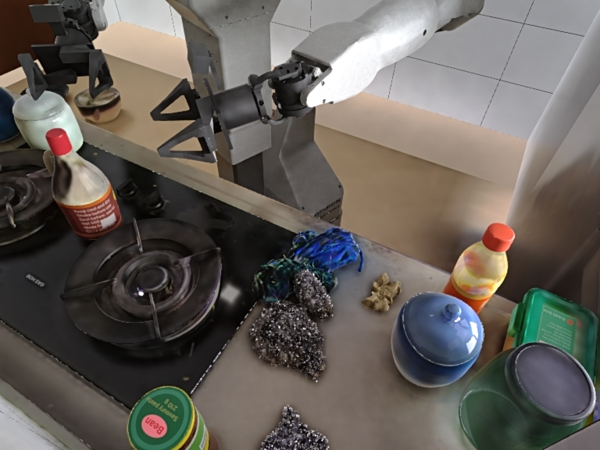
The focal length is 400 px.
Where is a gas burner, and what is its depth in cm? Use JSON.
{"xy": [83, 317], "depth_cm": 60.9}
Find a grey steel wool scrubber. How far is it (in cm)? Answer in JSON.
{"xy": [279, 335], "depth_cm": 61.7}
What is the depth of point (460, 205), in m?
1.954
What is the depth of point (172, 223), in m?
0.744
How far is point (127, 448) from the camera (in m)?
0.535
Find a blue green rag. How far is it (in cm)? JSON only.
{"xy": [337, 252], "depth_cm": 72.0}
